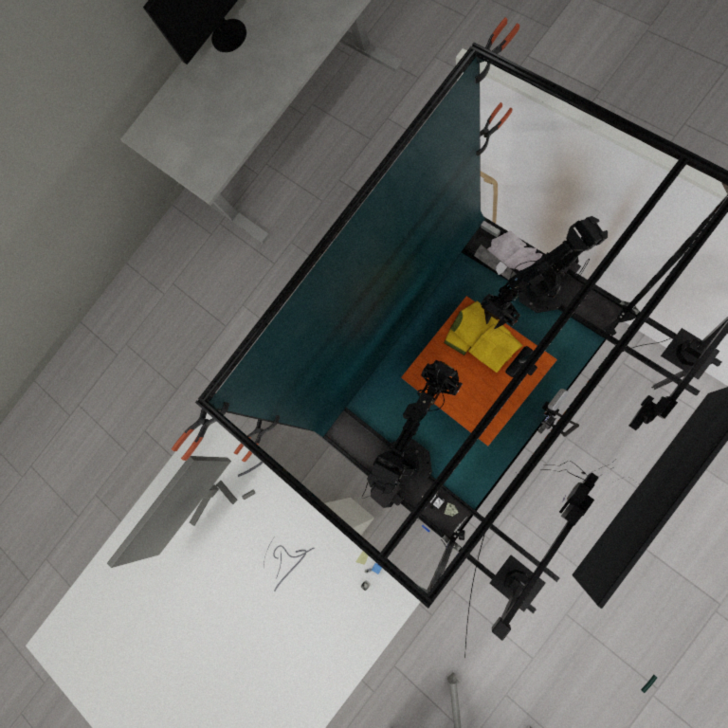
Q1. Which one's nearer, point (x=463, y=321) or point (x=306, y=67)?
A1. Point (x=463, y=321) is nearer the lens.

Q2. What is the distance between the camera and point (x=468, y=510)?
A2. Estimated at 2.18 m.

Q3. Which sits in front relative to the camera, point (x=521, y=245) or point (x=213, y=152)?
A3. Looks like point (x=521, y=245).

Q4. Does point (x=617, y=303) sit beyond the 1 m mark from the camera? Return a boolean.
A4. true

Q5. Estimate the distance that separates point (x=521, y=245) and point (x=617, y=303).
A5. That's roughly 0.46 m.

